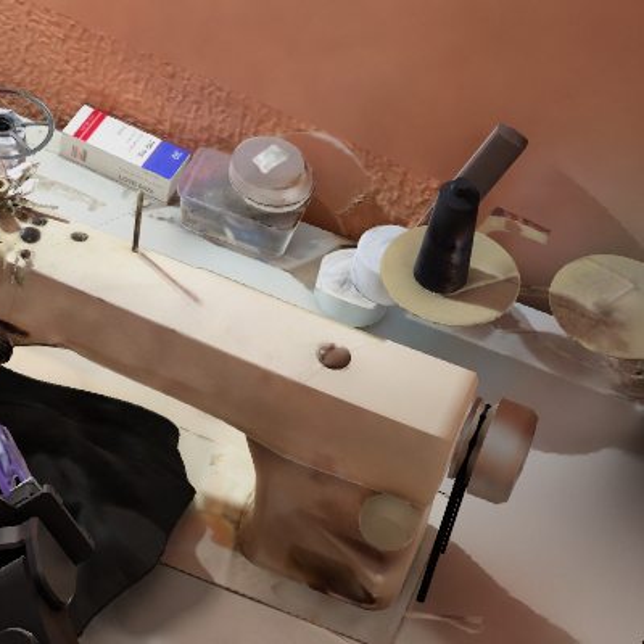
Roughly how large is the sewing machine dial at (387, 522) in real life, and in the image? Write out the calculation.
Physical span ≈ 4.5 cm
Opposite edges: (362, 510), (414, 535)
Span in the image = √((414 − 362)² + (535 − 510)²) = 58 px
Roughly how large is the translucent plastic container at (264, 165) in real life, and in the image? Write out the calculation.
Physical span ≈ 7.7 cm
Opposite edges: (240, 143), (301, 204)
Span in the image = √((301 − 240)² + (204 − 143)²) = 86 px
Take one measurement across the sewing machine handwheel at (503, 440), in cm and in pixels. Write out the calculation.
Physical span ≈ 7.9 cm
Opposite edges: (482, 498), (518, 403)
Span in the image = √((518 − 482)² + (498 − 403)²) = 102 px
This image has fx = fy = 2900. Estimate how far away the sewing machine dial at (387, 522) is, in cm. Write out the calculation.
Depth = focal length × physical span ÷ span in the image = 2900 × 4.5 ÷ 58 = 225.0 cm
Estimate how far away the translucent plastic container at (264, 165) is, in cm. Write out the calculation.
Depth = focal length × physical span ÷ span in the image = 2900 × 7.7 ÷ 86 = 259.7 cm
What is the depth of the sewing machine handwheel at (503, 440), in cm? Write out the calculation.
Depth = focal length × physical span ÷ span in the image = 2900 × 7.9 ÷ 102 = 224.6 cm
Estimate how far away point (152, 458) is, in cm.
242.3
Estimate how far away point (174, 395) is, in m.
2.309
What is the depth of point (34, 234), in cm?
229.7
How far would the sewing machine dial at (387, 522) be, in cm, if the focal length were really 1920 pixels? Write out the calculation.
Depth = focal length × physical span ÷ span in the image = 1920 × 4.5 ÷ 58 = 149.0 cm
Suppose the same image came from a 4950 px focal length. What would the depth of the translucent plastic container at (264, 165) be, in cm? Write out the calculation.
Depth = focal length × physical span ÷ span in the image = 4950 × 7.7 ÷ 86 = 443.2 cm
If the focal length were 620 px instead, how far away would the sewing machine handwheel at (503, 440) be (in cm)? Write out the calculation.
Depth = focal length × physical span ÷ span in the image = 620 × 7.9 ÷ 102 = 48.0 cm
